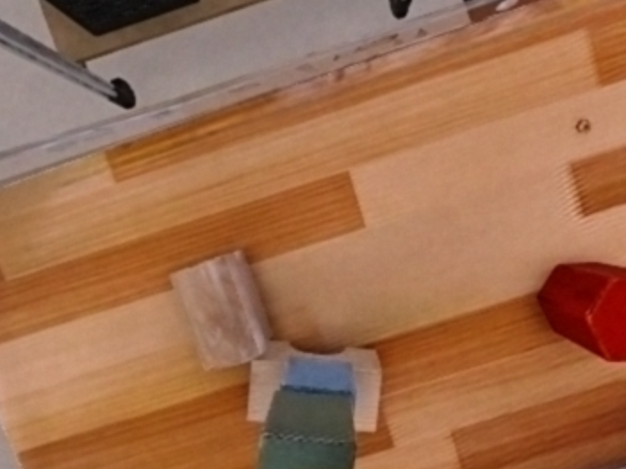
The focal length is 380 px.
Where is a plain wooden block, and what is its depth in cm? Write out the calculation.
Pixel: (241, 336)
Opposite edges: (205, 261), (242, 363)
Apparent span = sqrt((242 - 205)^2 + (363 - 261)^2) = 109 px
Physical span: about 4.9 cm
Distance = focal length * physical span / apparent span = 380 * 4.9 / 109 = 17.1 cm
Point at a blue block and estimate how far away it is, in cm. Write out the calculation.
Pixel: (330, 373)
Opposite edges: (285, 370), (356, 390)
Apparent span = sqrt((356 - 285)^2 + (390 - 370)^2) = 74 px
Physical span: about 3.1 cm
Distance = focal length * physical span / apparent span = 380 * 3.1 / 74 = 15.9 cm
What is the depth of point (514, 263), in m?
0.201
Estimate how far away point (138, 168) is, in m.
0.198
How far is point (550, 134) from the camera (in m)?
0.195
